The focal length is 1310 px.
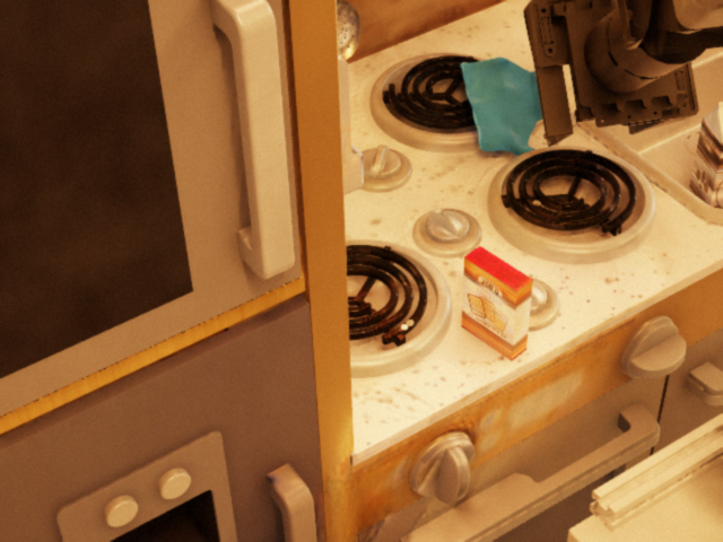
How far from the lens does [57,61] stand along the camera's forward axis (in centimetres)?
56.8

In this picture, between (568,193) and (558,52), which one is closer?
(558,52)

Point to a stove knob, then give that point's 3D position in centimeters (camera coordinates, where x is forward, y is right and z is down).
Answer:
(440, 229), at (102.0, 6.1, -3.2)

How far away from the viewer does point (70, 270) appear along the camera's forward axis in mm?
642

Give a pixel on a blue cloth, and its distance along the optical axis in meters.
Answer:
[503, 112], 1.108 meters

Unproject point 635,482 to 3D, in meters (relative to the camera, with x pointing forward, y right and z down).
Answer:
(0.794, 0.166, 0.128)

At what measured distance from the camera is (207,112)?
0.633m

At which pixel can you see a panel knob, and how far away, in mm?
(441, 477), 939 mm

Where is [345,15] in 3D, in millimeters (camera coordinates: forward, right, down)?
(1159, -14, -226)

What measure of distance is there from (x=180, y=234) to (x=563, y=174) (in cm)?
47.2

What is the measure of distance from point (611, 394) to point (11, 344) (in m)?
0.543

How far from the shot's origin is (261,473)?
0.833 metres

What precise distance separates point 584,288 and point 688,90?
6.55 inches

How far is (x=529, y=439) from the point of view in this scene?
100.7 centimetres

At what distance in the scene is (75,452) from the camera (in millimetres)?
721

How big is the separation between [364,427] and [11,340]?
0.311 metres

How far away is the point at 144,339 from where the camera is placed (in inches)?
27.56

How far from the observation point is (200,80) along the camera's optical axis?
0.619 meters

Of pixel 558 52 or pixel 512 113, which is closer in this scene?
pixel 558 52
